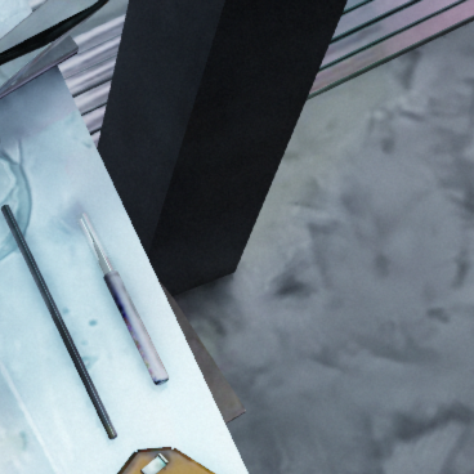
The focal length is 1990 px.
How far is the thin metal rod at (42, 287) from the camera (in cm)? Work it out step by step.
Physical size ~ 17.5 cm
Edges: (3, 204), (114, 439)
Apparent size = sqrt((114 - 3)**2 + (439 - 204)**2) = 260 px
Distance = focal length * physical size / apparent size = 1990 * 17.5 / 260 = 133.9 cm
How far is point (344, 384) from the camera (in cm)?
220.5
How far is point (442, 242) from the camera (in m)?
2.267
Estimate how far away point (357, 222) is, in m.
2.268
